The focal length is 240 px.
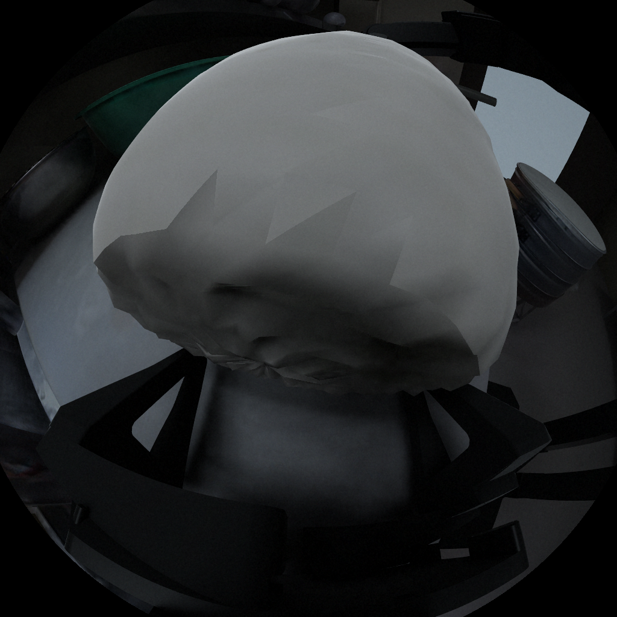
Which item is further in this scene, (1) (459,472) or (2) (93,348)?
(2) (93,348)

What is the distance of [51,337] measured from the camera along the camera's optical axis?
0.129m

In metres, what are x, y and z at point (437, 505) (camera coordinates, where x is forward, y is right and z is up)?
(0.060, 0.050, -0.076)

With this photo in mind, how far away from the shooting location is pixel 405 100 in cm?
2.7

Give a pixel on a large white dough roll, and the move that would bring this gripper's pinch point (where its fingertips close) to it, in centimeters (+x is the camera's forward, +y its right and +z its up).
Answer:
[355,267], offset (-8.6, 0.8, 2.8)

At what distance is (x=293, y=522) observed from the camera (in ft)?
0.280

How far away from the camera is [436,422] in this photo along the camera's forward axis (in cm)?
11.1

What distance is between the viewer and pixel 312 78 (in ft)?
0.084

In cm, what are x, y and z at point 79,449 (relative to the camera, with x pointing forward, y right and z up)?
(3.0, -5.5, -3.4)

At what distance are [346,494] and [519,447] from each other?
9.0 centimetres

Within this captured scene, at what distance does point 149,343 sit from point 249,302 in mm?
138

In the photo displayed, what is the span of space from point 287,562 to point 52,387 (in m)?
0.216

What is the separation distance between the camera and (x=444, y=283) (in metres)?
0.028

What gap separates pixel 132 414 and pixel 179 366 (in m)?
0.033

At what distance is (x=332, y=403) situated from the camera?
0.119 m

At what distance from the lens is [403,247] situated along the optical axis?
2.6 cm

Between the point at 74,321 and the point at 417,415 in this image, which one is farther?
the point at 74,321

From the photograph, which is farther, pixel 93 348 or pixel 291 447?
pixel 93 348
